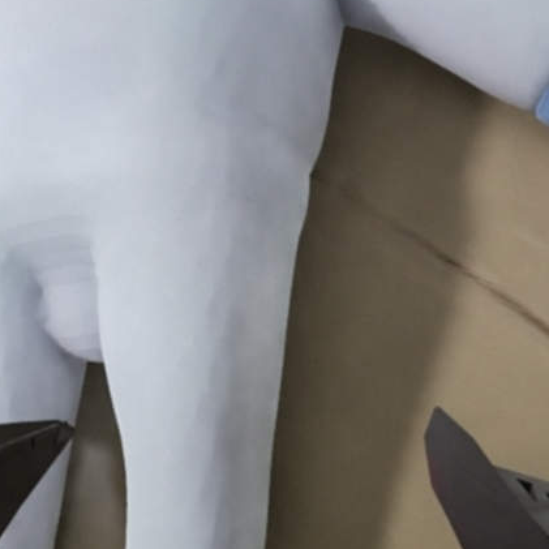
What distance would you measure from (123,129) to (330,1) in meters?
0.090

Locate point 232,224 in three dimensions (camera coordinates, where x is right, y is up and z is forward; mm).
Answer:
(-13, 15, 183)

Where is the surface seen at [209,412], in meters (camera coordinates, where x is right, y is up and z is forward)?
(-0.020, -0.043, 0.180)

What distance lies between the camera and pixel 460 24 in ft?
0.666

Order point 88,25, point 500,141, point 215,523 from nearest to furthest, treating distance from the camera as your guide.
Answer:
1. point 215,523
2. point 88,25
3. point 500,141

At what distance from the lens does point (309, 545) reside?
0.214 meters

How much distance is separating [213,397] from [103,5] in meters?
0.131

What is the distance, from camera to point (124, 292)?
0.187 metres

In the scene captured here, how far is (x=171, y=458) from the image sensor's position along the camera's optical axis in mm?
180

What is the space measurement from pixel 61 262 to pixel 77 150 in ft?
0.137

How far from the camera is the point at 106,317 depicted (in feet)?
0.641

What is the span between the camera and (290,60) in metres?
0.203

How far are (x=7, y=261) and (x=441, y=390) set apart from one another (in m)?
0.167

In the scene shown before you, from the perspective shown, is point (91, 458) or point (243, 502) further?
point (91, 458)

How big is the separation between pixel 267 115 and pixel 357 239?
68 millimetres

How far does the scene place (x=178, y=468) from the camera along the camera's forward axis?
18.0 cm

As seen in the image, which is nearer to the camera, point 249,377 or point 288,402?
point 249,377

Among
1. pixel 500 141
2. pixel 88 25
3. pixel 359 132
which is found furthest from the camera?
pixel 359 132

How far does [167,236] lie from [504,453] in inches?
5.26

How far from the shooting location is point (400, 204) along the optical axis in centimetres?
24.0

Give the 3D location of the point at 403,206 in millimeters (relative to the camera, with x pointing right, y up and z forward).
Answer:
(52, 27, 239)

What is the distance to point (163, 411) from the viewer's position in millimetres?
181

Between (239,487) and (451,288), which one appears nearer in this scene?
(239,487)
